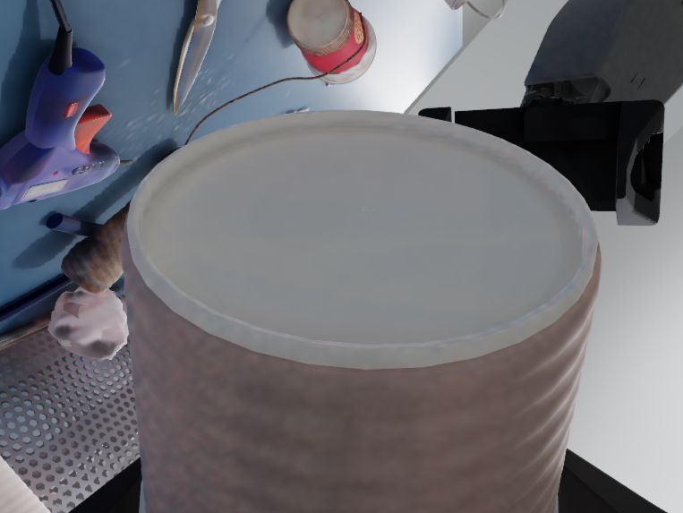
How far would I have to move to get from point 190,151 to the blue hot glue gun at 30,166 in a straight line? -> Best guess: 11.2 inches.
closest to cam between point 127,485 and point 16,136? -> Point 127,485 is closer to the camera.
Is the blue hot glue gun at 30,166 in excess of 7 inches from the lens? (Y/N) -> Y.
Is point 665,22 further back in the scene than point 198,114? (Y/N) -> N.
Work out how far point 520,444 is from the camera's viewpoint. -> Estimated at 2.1 inches.
